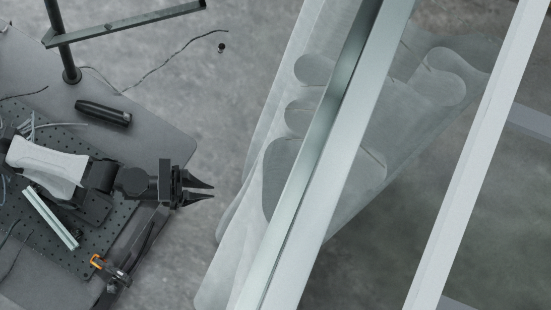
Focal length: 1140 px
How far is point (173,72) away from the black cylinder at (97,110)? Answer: Roughly 1.10 m in a straight line.
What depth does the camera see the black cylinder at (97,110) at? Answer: Close to 2.97 m.
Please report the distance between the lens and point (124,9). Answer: Close to 4.10 m.
